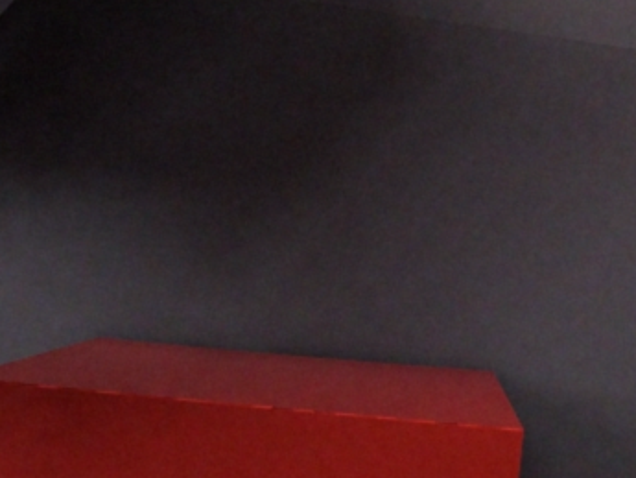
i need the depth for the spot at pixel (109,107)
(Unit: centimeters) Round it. approximately 41 centimetres
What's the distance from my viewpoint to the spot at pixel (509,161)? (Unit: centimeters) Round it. approximately 34 centimetres
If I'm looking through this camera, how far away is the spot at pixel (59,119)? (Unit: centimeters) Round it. approximately 42 centimetres
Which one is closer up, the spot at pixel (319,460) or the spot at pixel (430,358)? the spot at pixel (319,460)
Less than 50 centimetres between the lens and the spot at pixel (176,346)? yes
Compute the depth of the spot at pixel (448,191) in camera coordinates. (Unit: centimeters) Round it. approximately 35 centimetres
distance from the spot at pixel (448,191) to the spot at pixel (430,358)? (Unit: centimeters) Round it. approximately 13 centimetres
